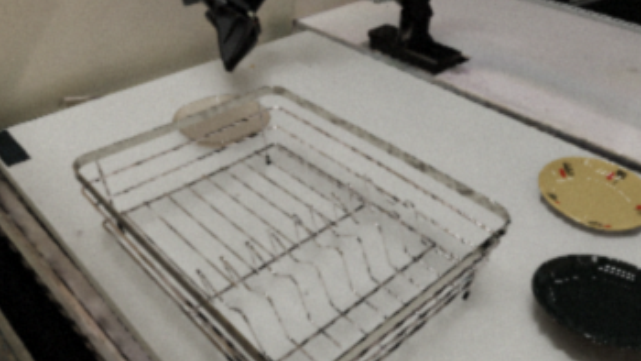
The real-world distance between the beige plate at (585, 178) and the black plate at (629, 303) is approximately 26.7 centimetres.
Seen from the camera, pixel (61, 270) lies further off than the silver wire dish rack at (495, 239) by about 13.6 centimetres.
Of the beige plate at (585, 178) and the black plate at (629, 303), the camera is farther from the beige plate.
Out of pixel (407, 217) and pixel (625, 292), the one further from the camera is pixel (407, 217).
